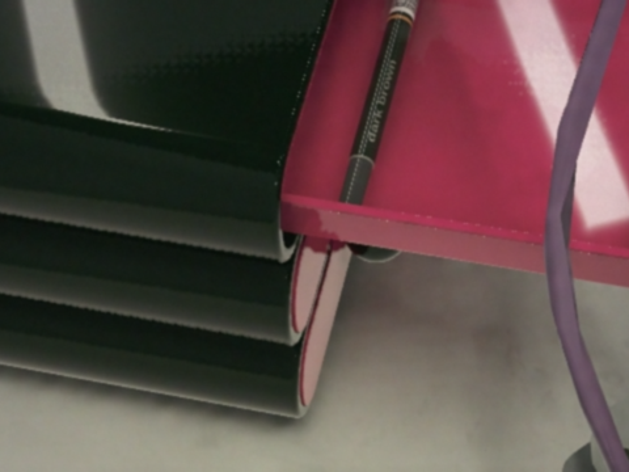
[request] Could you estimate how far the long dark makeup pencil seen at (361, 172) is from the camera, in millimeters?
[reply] 655 mm.
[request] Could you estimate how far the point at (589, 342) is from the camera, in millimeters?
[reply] 771 mm.
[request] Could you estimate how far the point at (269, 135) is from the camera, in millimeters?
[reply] 613 mm.
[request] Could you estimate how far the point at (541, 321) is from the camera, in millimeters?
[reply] 779 mm.
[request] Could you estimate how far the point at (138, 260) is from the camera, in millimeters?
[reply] 668 mm.
